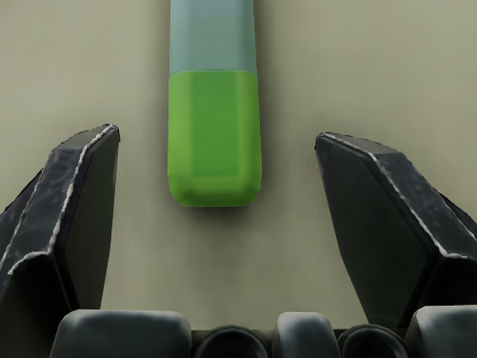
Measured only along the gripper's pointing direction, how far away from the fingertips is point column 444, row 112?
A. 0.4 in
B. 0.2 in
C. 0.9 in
C
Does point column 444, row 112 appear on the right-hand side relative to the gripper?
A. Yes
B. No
A
